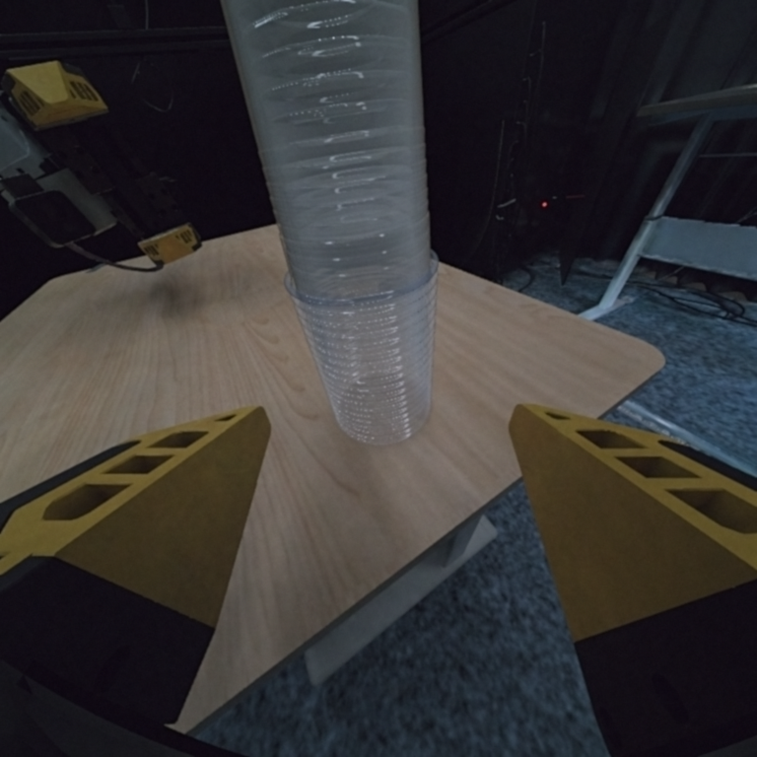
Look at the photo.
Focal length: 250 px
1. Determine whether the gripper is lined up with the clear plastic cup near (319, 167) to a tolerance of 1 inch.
No.
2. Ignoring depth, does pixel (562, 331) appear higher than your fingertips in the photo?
Yes.
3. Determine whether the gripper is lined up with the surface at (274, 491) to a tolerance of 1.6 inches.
No.
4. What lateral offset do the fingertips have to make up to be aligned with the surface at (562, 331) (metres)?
About 0.154 metres to the right, I think.
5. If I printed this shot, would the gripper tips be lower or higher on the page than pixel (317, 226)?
The gripper tips are lower in the shot.
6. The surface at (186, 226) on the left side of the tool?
Yes.
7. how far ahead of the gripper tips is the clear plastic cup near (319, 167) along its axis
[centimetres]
Close to 2.2 centimetres.
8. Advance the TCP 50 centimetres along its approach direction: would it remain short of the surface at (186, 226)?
No.
